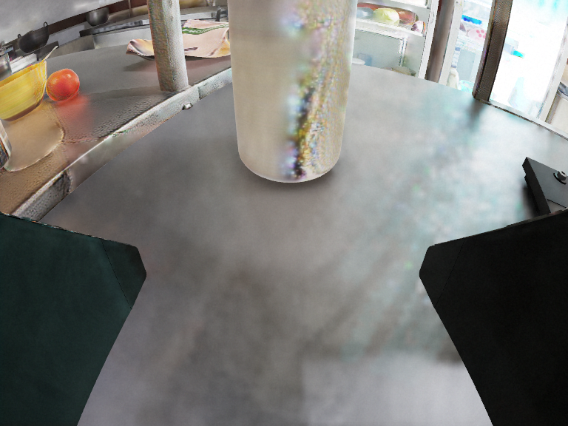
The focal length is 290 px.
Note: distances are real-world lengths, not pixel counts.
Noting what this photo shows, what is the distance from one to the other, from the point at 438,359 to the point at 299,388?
0.200ft

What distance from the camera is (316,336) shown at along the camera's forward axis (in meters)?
0.11

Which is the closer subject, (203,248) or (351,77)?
(203,248)

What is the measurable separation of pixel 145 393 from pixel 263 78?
0.15 metres

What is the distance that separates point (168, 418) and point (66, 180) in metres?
0.18

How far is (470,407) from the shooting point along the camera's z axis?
0.08 m

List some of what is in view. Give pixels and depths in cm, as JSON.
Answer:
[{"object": "cream cylindrical container", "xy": [303, 110], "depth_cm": 14.4}, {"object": "yellow round container", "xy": [28, 83], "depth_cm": 24.5}, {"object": "red tomato", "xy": [61, 83], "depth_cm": 26.6}]

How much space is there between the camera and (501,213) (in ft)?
0.55

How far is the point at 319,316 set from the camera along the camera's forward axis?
4.69 inches

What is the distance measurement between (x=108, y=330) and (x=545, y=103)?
1930 millimetres

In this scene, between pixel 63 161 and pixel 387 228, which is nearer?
pixel 387 228

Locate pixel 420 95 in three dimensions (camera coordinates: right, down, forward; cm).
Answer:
(17.5, -15.0, 32.2)

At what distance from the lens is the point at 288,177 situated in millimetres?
175

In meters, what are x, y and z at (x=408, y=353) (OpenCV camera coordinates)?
(0.052, 0.059, 0.104)

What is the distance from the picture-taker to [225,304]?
123 mm

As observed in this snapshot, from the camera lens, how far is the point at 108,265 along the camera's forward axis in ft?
0.20

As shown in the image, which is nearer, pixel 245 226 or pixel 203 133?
pixel 245 226

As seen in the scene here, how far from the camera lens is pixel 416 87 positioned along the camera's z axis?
34.6 centimetres
